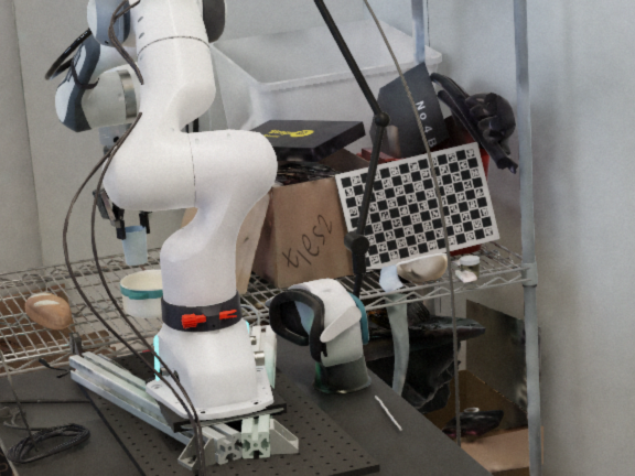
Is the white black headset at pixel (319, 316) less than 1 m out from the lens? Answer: no
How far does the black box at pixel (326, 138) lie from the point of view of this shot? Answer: 3.42 m
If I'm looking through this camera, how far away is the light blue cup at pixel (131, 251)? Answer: 3.24 m
